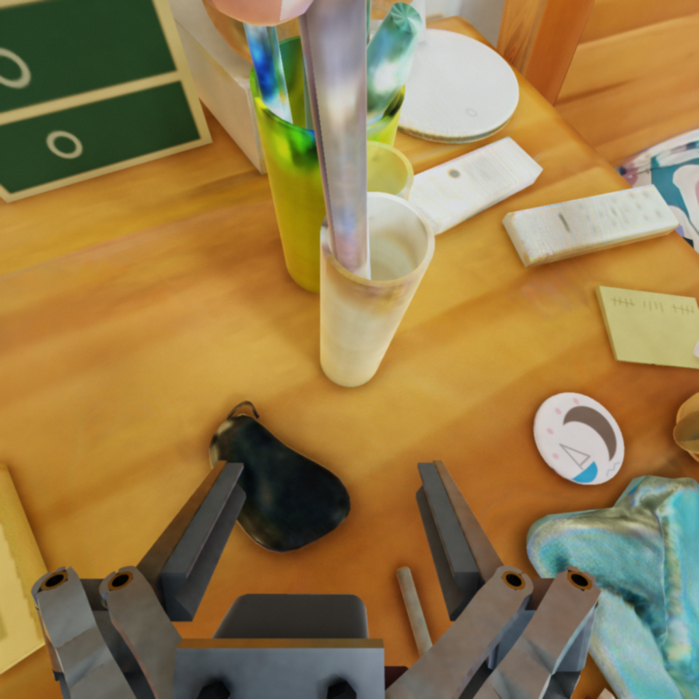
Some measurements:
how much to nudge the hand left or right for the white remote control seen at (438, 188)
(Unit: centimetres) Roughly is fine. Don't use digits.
Eight centimetres right

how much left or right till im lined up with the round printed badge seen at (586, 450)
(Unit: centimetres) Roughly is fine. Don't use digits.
Fifteen centimetres right

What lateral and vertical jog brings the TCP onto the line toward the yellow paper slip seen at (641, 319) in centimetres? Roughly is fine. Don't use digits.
Twenty-two centimetres right, six centimetres up

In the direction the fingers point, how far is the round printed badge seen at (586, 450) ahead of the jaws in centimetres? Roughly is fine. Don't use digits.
Three centimetres

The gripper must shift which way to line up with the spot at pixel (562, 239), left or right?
Right

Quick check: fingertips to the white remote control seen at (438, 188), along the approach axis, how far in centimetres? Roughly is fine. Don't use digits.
Thirteen centimetres

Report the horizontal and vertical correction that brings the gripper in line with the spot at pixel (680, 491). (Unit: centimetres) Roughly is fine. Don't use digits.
Twenty-one centimetres right, three centimetres down

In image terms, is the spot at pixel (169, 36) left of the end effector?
Yes

